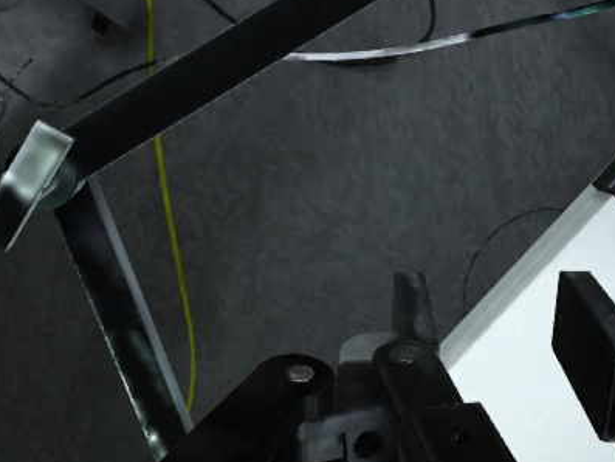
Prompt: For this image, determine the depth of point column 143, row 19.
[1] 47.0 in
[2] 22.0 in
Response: 1

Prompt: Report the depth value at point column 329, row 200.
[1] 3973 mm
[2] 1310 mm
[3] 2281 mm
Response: 2

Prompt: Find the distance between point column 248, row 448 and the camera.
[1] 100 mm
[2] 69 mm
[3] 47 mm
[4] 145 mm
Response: 1

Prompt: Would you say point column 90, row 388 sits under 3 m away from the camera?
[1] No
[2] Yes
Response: 2

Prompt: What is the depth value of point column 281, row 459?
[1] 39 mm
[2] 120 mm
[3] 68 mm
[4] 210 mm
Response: 2

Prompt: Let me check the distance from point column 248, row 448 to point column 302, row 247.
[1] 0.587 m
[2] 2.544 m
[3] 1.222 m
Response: 3

